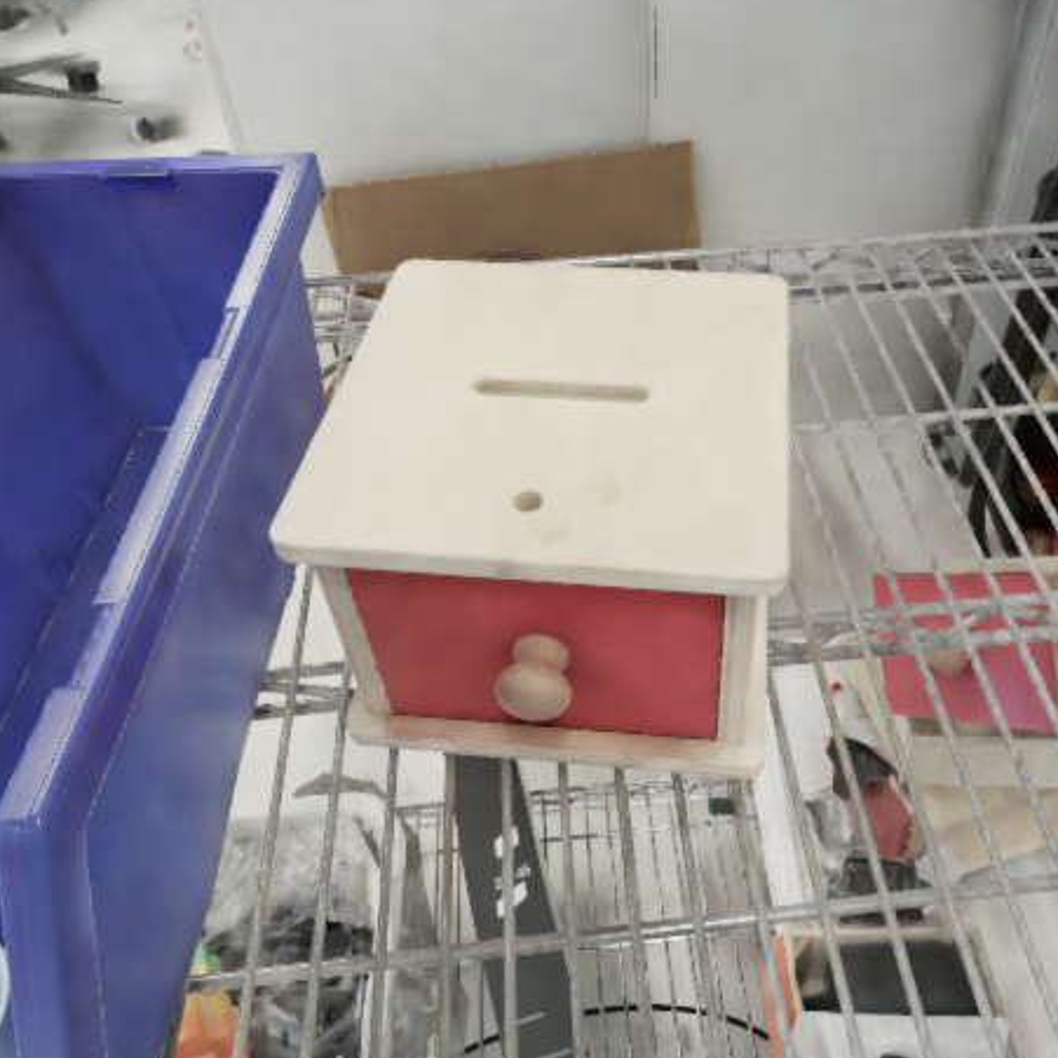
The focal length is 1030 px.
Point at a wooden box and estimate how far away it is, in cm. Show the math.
Pixel: (540, 437)
Edges: (281, 505), (788, 528)
Span in the image = √((788 − 281)² + (528 − 505)²) = 508 px
True span ≈ 14.9 cm
Depth = focal length × true span / span in the image = 1030 × 14.9 / 508 = 30.2 cm
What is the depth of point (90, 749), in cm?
22.6
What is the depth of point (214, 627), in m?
0.326
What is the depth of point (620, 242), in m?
1.247
